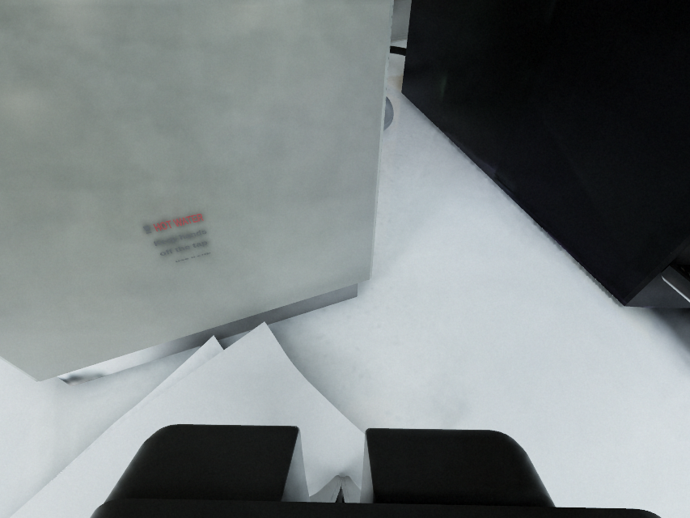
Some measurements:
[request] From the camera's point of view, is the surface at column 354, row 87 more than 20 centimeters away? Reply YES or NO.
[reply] NO.
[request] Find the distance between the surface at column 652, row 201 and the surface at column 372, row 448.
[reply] 21.6 centimeters.
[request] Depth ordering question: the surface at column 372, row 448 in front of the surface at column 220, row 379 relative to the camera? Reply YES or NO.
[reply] YES.
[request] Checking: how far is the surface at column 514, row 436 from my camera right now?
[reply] 17.9 centimeters.
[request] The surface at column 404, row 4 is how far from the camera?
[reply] 47.1 centimeters.
